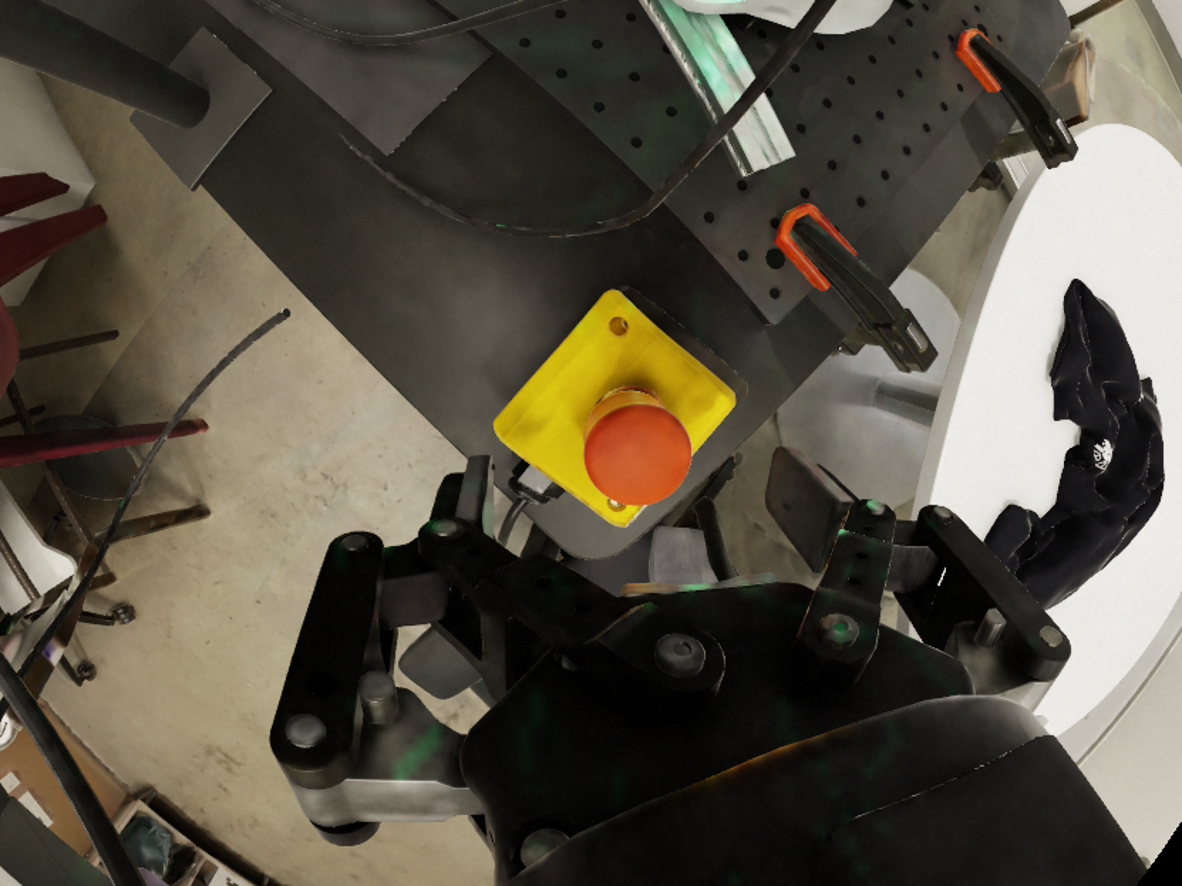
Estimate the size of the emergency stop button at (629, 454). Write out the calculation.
Actual size ≈ 3.5 cm
Endpoints: (599, 490), (667, 411)
Apparent size = sqrt((667 - 599)^2 + (490 - 411)^2) = 104 px
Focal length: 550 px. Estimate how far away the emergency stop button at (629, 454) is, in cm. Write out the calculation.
Depth = focal length * actual size / apparent size = 550 * 3.5 / 104 = 18.5 cm
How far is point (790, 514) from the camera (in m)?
0.138
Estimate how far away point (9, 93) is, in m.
0.835
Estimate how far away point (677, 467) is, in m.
0.177
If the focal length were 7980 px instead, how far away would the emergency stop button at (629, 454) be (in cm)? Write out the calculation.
Depth = focal length * actual size / apparent size = 7980 * 3.5 / 104 = 268.6 cm
